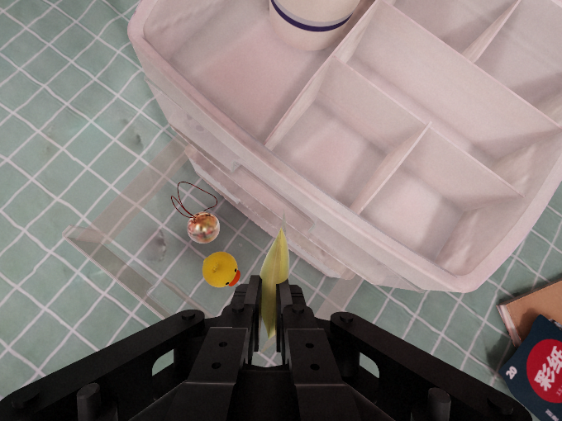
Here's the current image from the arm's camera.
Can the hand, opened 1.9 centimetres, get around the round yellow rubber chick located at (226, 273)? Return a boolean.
False
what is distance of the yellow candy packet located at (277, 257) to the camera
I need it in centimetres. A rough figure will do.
14
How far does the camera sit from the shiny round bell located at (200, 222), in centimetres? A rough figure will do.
25
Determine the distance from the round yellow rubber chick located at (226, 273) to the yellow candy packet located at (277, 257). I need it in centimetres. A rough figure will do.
11
